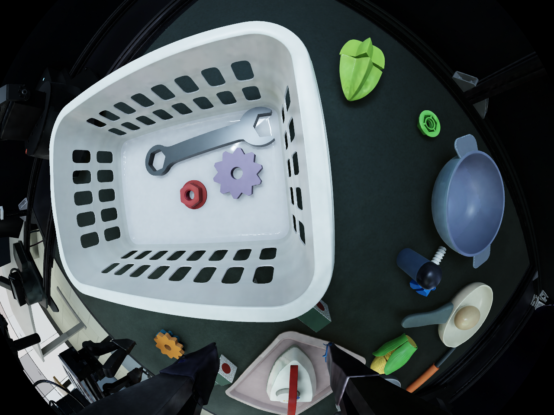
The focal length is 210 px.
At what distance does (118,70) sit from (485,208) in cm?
42.8

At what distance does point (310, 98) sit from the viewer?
0.102m

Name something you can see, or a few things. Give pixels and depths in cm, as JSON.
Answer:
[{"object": "white toy iron", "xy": [287, 369], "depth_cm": 21.8}, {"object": "toy spanner", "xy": [187, 150], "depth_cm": 21.1}, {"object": "light green toy vegetable", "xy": [355, 79], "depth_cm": 17.2}, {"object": "blue grey pot", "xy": [473, 207], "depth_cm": 19.5}, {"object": "white basket", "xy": [268, 52], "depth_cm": 11.6}]

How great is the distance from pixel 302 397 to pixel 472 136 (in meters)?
0.419

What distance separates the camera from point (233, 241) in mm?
224

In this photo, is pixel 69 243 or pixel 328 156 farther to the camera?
pixel 69 243

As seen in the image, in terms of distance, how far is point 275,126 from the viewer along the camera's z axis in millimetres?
210

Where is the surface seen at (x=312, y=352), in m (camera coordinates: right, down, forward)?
(0.050, 0.203, 0.240)

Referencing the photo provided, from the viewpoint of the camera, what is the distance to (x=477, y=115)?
0.172m

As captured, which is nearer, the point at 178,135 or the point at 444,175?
the point at 444,175

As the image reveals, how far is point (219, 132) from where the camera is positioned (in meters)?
0.206

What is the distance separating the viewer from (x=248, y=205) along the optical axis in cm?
22.2

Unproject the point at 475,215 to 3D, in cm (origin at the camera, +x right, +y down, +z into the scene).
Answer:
(26.9, 1.1, 19.2)

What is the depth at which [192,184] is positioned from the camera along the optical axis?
212mm

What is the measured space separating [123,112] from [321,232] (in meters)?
0.220

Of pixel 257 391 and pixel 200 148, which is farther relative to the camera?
pixel 257 391

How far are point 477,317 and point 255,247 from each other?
1.168 ft

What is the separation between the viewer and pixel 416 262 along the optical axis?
0.181m
